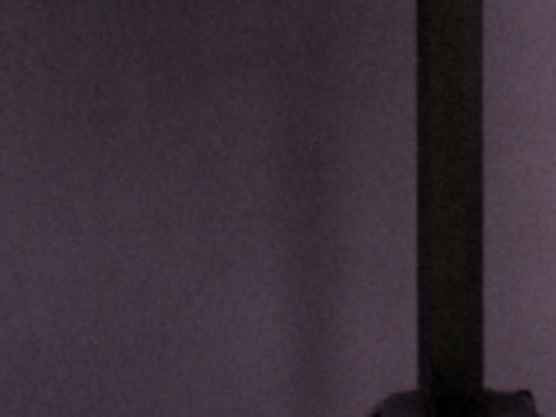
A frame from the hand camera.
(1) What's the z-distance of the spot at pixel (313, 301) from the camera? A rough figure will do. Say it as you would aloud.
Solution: sixteen centimetres
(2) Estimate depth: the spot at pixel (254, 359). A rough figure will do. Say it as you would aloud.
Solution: sixteen centimetres
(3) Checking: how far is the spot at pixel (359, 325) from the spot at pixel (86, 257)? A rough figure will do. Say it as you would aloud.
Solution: five centimetres
